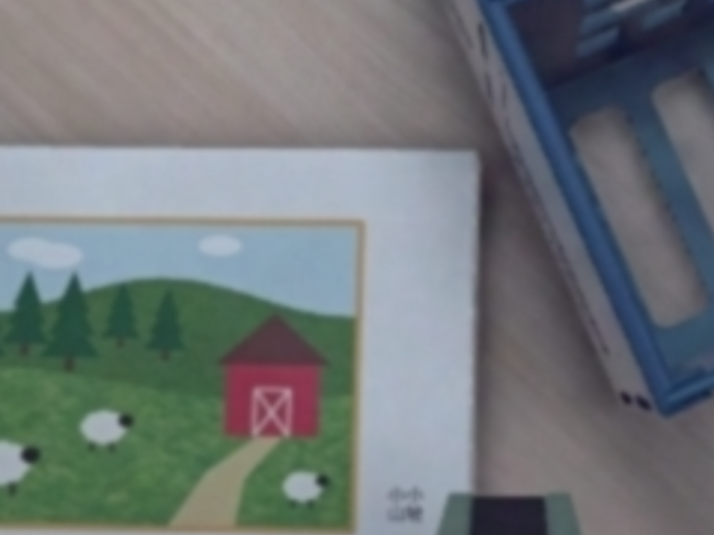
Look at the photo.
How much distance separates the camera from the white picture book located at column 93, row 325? 28.0 cm
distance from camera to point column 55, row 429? 27.9 cm
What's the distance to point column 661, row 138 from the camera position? 27.0 cm
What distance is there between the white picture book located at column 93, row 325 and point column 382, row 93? 9.6 cm
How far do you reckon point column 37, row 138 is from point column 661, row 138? 16.9 cm
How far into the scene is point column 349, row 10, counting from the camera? 29.3 cm
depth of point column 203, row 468 27.2 cm
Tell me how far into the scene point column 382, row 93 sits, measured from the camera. 28.9 cm
